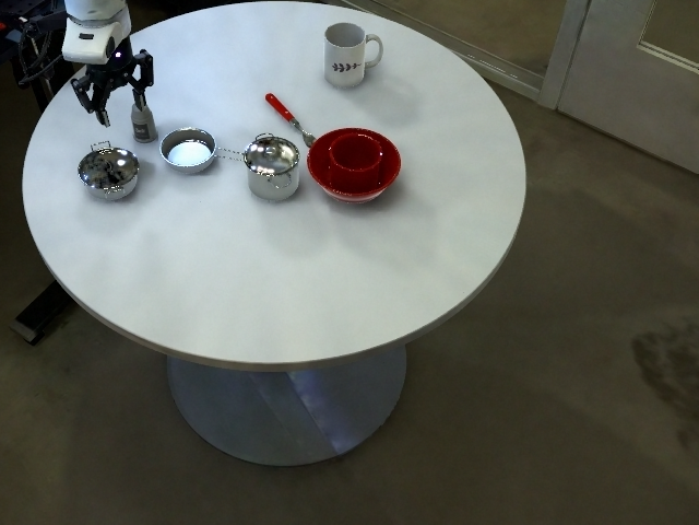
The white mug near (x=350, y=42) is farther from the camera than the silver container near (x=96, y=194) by 0.22m.
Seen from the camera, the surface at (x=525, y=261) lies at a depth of 2.33m.
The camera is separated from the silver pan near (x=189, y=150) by 1.52m.
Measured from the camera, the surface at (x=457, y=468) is 1.94m away.
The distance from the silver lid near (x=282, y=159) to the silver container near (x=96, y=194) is 0.32m.
